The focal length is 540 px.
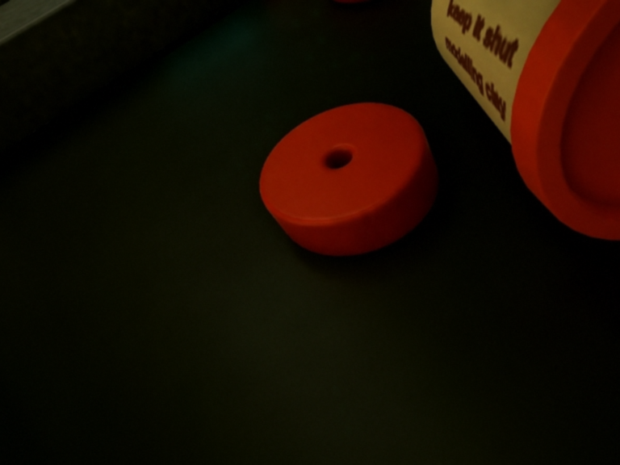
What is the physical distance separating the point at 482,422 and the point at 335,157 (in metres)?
0.060

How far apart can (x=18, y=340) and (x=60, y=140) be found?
0.260 feet

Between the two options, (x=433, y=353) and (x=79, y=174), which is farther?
(x=79, y=174)

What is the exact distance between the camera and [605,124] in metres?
0.079

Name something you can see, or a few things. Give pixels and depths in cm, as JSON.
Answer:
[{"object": "red disc", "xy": [337, 193], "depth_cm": 10.5}]

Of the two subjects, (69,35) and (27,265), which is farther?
(69,35)

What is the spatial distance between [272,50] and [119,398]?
0.385 feet

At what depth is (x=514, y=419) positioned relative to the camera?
80mm

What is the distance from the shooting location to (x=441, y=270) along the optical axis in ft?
0.331

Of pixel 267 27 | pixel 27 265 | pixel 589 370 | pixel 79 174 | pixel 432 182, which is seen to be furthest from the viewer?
pixel 267 27

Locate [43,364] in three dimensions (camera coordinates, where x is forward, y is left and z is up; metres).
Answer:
(0.118, 0.057, -0.028)

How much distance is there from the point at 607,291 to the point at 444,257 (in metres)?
0.028

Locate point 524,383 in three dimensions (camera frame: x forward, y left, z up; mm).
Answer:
(83, -33, -24)

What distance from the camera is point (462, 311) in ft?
0.309

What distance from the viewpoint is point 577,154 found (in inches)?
3.20

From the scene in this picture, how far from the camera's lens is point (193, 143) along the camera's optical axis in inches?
6.10

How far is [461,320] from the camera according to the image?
93mm

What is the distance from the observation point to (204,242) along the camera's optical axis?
4.98 inches
